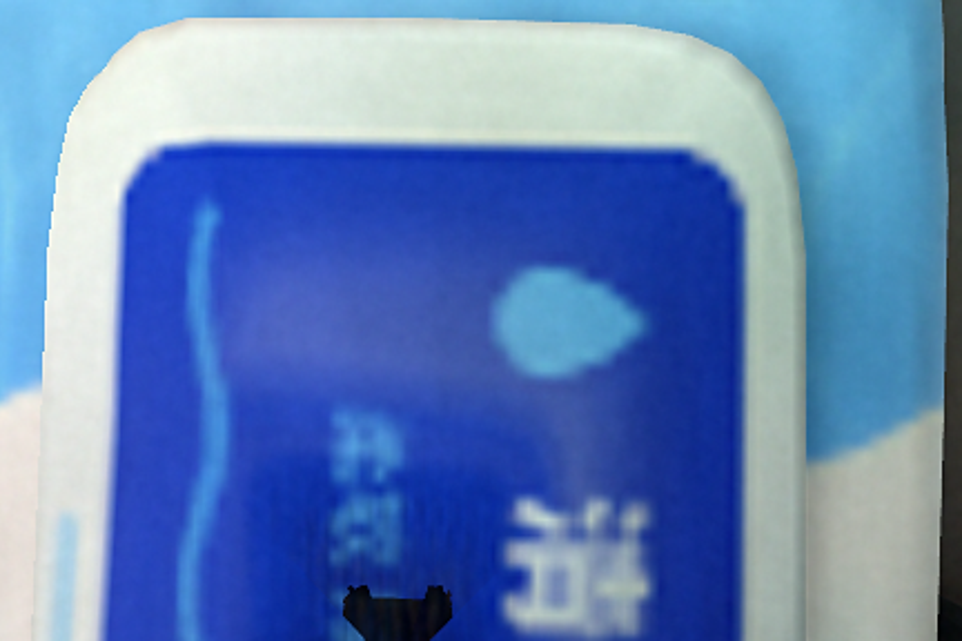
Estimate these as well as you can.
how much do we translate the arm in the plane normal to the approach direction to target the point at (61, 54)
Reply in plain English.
Getting the TCP in line with the point at (61, 54) takes 30 mm to the left and 59 mm up.
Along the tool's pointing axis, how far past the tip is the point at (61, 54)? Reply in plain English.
The remaining forward travel before the fingers are even with the point at (61, 54) is 6 mm.
